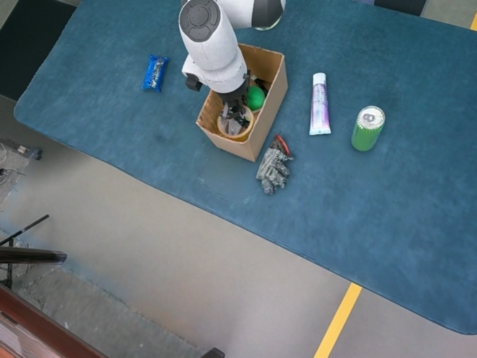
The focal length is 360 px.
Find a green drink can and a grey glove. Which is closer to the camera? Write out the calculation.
Green drink can: at (365, 141), depth ≈ 82.5 cm
Grey glove: at (273, 156), depth ≈ 90.8 cm
Compare the depths: 82.5 < 90.8
Closer to the camera: green drink can
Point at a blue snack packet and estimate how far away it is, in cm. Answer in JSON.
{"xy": [156, 65], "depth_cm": 104.5}
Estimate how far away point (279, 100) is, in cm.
94.1
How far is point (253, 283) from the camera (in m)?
1.599
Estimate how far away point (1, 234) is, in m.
1.929
